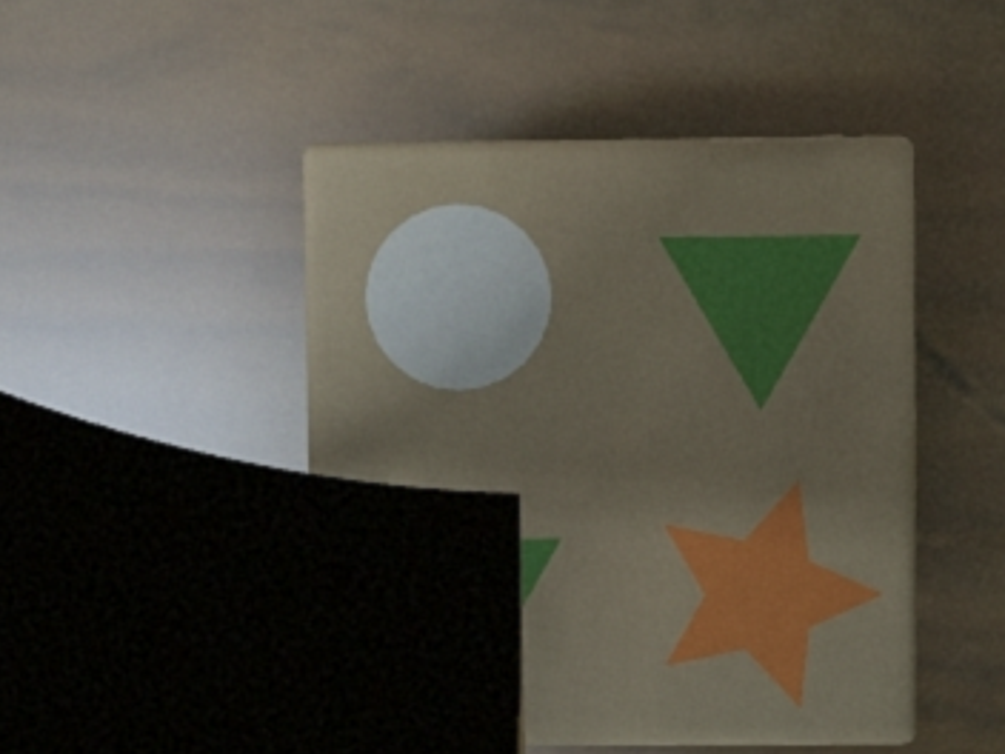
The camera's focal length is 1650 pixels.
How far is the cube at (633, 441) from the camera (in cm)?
13.3
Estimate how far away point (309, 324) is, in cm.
13.3
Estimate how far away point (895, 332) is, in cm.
13.1
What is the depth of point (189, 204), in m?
0.182
